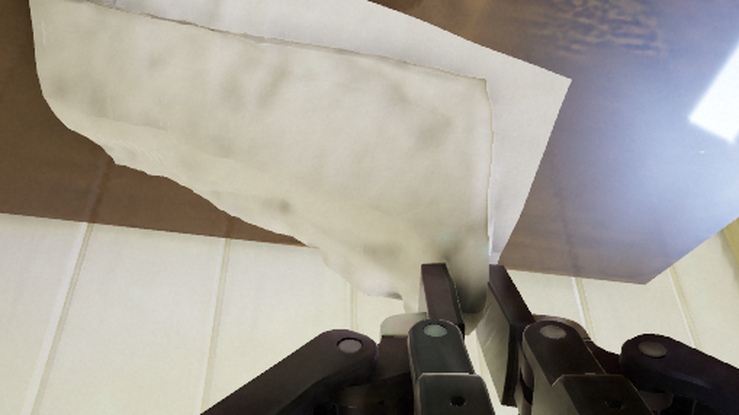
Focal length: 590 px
Comparing the spot at pixel column 151, row 377 and the spot at pixel column 119, row 122, the smaller distance from the camera belongs to the spot at pixel column 119, row 122.
Comparing the spot at pixel column 723, row 330 and the spot at pixel column 469, row 141, the smaller distance from the camera belongs to the spot at pixel column 469, row 141.
Comparing the spot at pixel column 340, row 367 and the spot at pixel column 484, row 215, the smaller distance from the camera belongs to the spot at pixel column 340, row 367.
Comparing the spot at pixel column 29, row 74 and the white folded cloth seen at column 260, row 128, the smaller distance from the camera belongs to the white folded cloth seen at column 260, row 128.
The straight-line distance between the white folded cloth seen at column 260, row 128 and the spot at pixel column 723, row 330 is 41 cm.
The 3D distance between the spot at pixel column 340, row 367 and the spot at pixel column 119, row 122 comes to 14 cm.
Taking depth into account, the spot at pixel column 484, row 215 and the spot at pixel column 29, row 74 are 20 cm apart.
